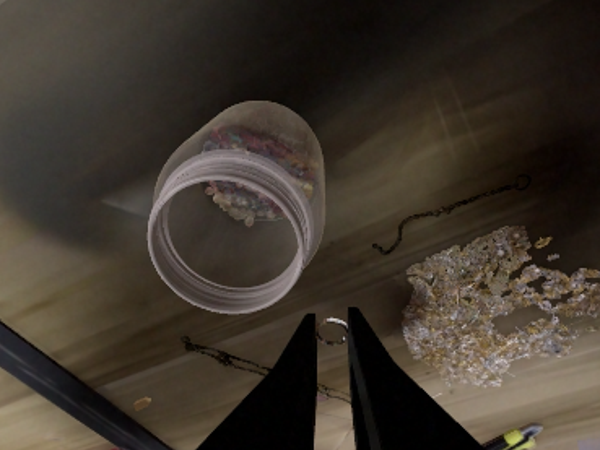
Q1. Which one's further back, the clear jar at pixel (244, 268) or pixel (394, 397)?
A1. The clear jar at pixel (244, 268).

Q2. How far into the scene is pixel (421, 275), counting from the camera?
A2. Approx. 0.276 m.

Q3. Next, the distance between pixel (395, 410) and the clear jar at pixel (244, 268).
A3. Approx. 0.154 m.

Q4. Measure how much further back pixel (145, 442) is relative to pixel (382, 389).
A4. Approx. 0.348 m.

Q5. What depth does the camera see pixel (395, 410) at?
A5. Approx. 0.057 m.

